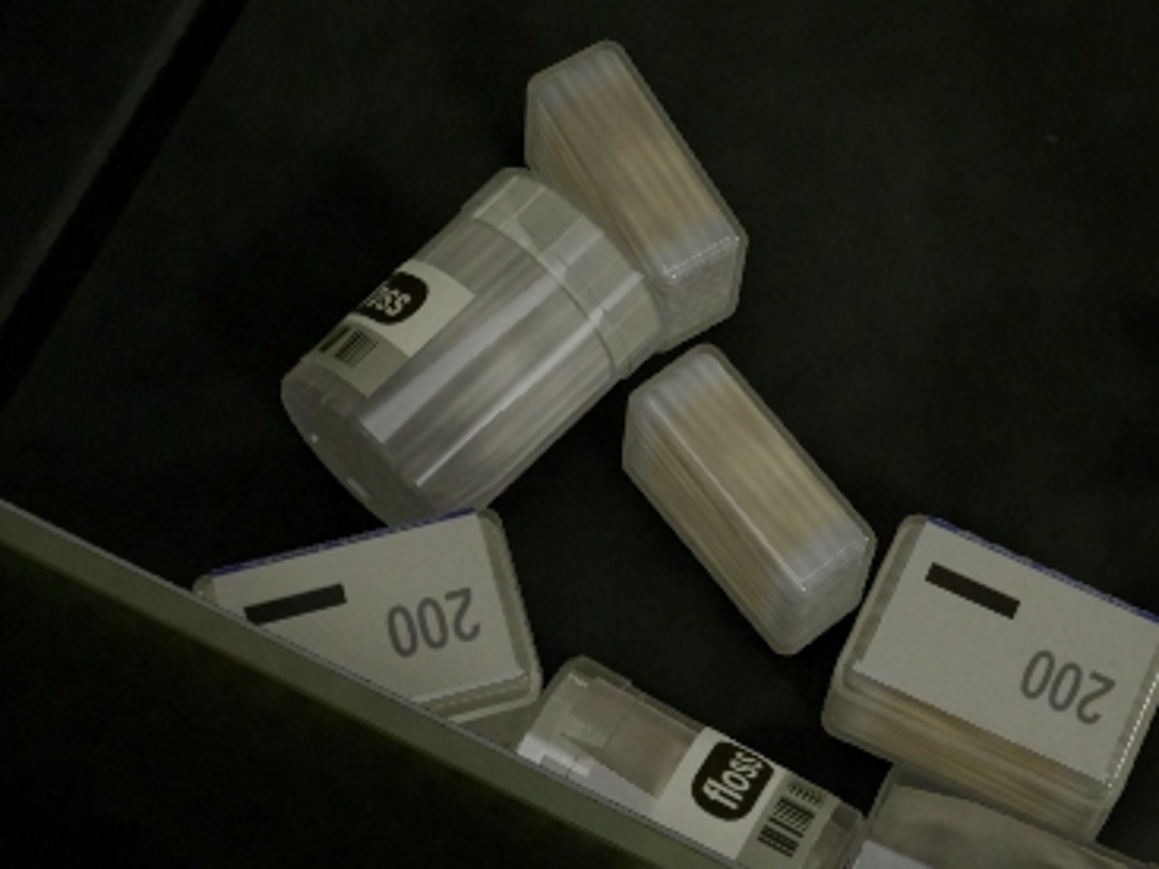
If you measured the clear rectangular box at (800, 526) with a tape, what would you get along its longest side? around 8.1cm
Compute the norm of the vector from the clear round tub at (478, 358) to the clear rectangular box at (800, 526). around 9.2cm
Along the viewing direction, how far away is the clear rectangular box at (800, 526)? around 94.4cm
